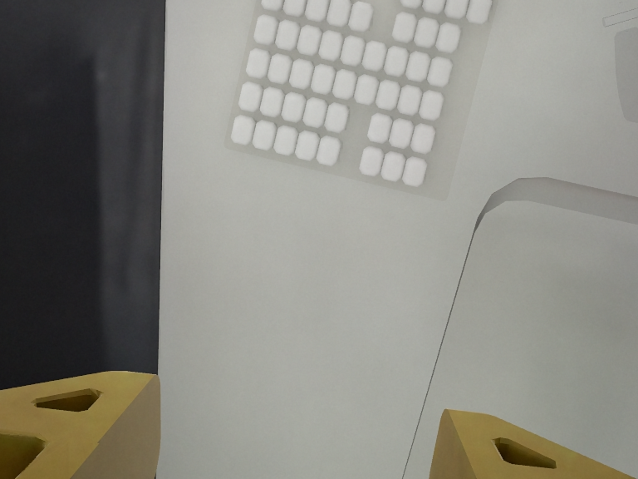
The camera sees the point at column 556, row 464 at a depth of 8.3 centimetres.
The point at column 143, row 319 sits 30.4 centimetres from the camera.
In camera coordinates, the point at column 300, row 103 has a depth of 29.2 centimetres.
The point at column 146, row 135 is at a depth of 29.7 centimetres.
